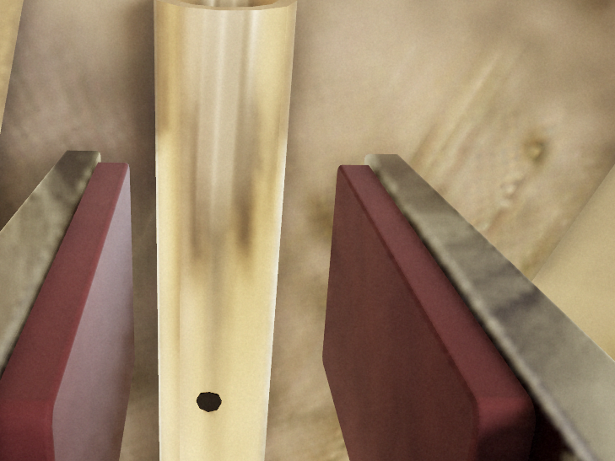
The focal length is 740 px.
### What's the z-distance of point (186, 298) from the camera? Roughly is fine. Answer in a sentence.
The depth is 9 centimeters.

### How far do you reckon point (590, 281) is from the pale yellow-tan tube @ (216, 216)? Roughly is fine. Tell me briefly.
approx 6 centimeters

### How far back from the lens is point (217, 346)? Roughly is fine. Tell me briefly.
9 centimeters, roughly.

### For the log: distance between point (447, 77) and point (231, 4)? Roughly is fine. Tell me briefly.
3 centimeters

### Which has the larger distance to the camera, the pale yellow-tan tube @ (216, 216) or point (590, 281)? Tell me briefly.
Probably point (590, 281).

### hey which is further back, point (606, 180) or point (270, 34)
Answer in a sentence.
Point (606, 180), it's more distant.

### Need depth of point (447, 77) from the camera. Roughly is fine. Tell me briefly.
Around 10 centimeters.

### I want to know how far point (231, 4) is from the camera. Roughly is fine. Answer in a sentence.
It's about 8 centimeters away.

